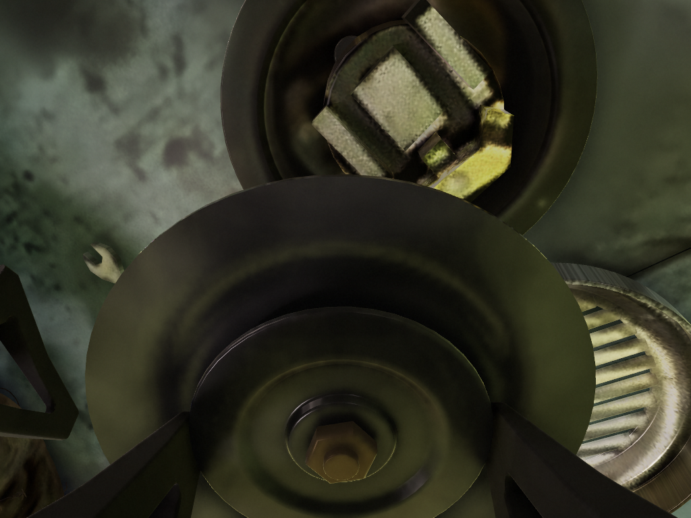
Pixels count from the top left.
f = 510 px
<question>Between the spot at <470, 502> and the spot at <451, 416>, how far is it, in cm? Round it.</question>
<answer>4 cm</answer>
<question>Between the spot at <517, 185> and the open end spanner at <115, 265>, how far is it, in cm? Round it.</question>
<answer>18 cm</answer>
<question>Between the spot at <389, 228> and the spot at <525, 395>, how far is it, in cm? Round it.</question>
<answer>5 cm</answer>
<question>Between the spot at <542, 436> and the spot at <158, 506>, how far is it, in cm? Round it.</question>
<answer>7 cm</answer>
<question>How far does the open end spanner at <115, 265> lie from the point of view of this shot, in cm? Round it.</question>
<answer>23 cm</answer>
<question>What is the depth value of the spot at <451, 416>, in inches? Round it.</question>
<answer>4 in</answer>
